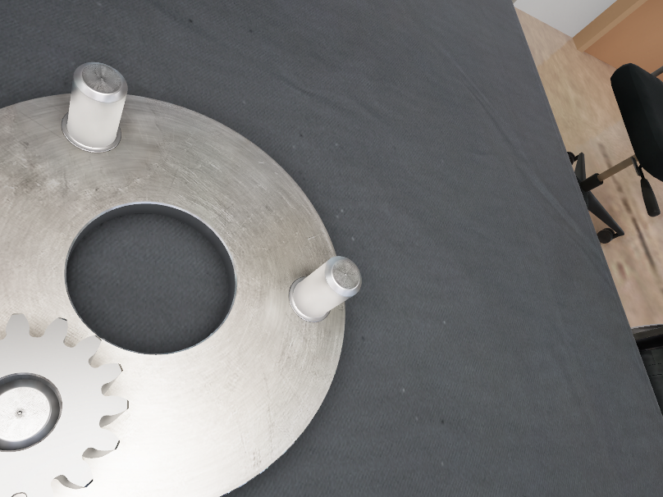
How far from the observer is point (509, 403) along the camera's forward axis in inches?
8.59

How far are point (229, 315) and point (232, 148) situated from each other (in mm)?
67

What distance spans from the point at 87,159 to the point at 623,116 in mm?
1766

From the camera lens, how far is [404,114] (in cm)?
26.7

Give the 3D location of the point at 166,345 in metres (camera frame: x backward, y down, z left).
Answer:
(-0.155, 0.031, 0.052)

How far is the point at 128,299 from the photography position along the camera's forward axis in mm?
155

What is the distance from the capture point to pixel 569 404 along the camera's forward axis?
0.24 metres

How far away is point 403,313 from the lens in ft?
0.69

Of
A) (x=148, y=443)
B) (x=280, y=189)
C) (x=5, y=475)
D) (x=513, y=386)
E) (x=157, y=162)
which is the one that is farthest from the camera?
(x=513, y=386)

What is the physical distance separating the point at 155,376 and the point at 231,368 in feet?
0.07

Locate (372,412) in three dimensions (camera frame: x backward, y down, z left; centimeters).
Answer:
(-18.1, 6.2, -1.5)

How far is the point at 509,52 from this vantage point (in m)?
0.36

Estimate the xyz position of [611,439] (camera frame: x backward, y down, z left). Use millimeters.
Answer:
(-244, 98, -144)

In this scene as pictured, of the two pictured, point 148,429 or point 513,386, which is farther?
point 513,386

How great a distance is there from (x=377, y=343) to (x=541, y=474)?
9.8cm

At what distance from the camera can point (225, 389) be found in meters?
0.15

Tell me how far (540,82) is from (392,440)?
30.7cm

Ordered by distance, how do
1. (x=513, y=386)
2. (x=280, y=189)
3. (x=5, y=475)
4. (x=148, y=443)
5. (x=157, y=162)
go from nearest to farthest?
(x=5, y=475), (x=148, y=443), (x=157, y=162), (x=280, y=189), (x=513, y=386)

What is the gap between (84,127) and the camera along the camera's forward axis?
0.15m

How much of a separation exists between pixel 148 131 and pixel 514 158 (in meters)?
0.23

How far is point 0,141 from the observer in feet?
0.48

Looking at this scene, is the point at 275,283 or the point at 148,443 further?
the point at 275,283

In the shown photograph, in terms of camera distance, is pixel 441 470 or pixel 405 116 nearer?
pixel 441 470
